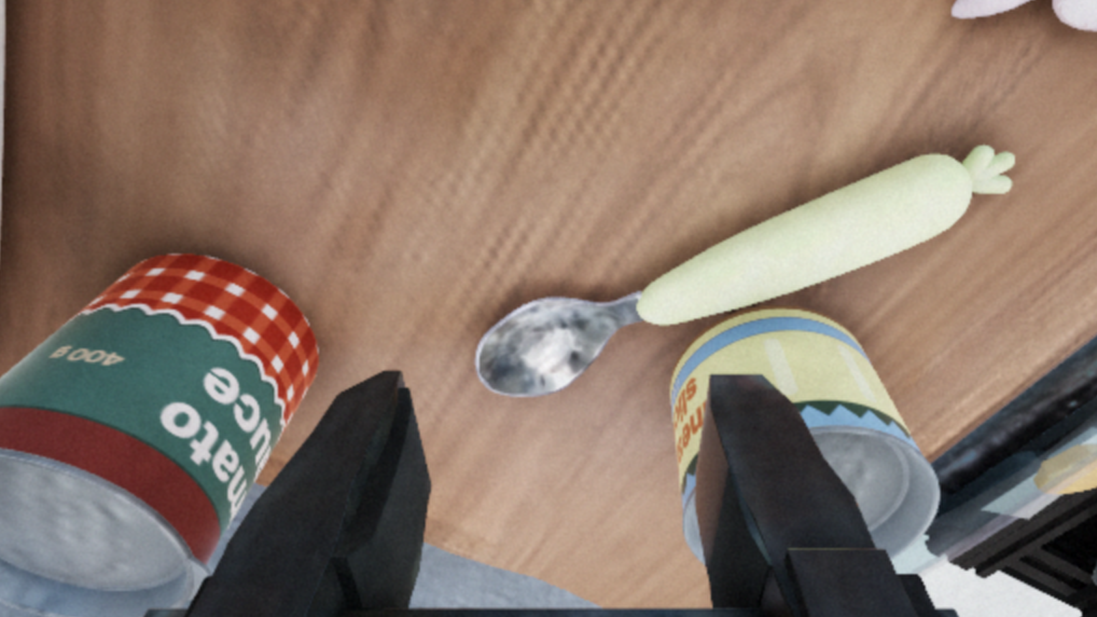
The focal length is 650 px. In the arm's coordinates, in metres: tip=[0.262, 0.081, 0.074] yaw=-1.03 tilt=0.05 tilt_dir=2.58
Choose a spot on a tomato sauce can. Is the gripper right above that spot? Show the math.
Tomato sauce can: pixel (129, 470)
Where the gripper would land: (581, 218)
Gap right in the picture ≈ -0.094 m
Gap up in the picture ≈ -0.024 m
Picture right, in the arm's axes = (cos(yaw), sin(yaw)) = (cos(-1.03), sin(-1.03)) = (0.515, -0.857)
Picture up, in the arm's axes = (-sin(yaw), cos(yaw)) = (0.857, 0.515)
Move = gap right * picture right + gap up * picture up = -0.094 * (0.515, -0.857) + (-0.024) * (0.857, 0.515) = (-0.069, 0.068) m
Goal = tip + move = (0.262, 0.081) + (-0.069, 0.068) = (0.193, 0.149) m
Distance to move = sqrt((-0.069)^2 + 0.068^2) = 0.097 m
Lined up (within 0.02 m)? 0.097 >= 0.02, so no
